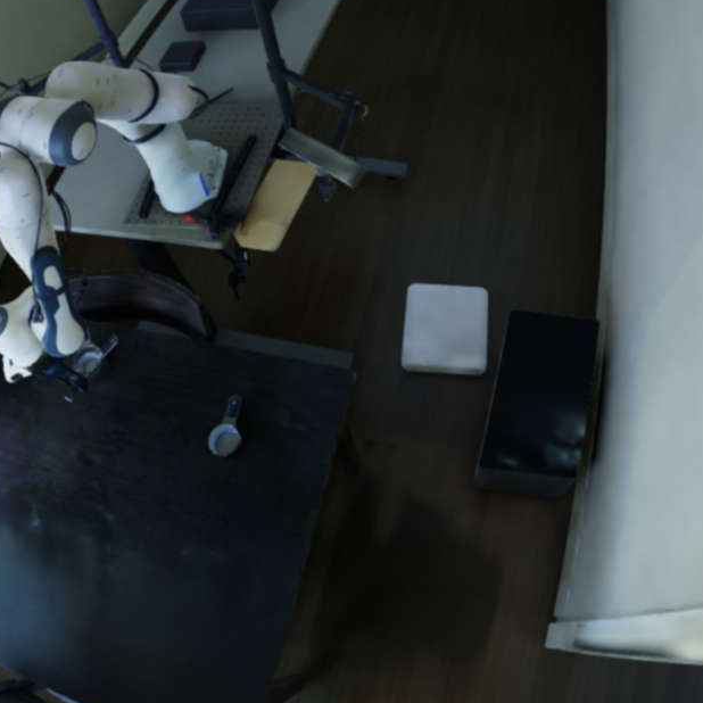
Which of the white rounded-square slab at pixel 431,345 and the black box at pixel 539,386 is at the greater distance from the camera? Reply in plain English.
That would be the white rounded-square slab.
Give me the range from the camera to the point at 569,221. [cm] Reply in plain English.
Looks like 245 cm.
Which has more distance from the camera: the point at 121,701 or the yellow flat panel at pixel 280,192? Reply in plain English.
The yellow flat panel at pixel 280,192 is the farther one.
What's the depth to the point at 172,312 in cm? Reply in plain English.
About 154 cm from the camera.
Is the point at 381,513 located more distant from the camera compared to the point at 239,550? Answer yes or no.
Yes
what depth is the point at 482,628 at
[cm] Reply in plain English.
Maybe 183 cm.
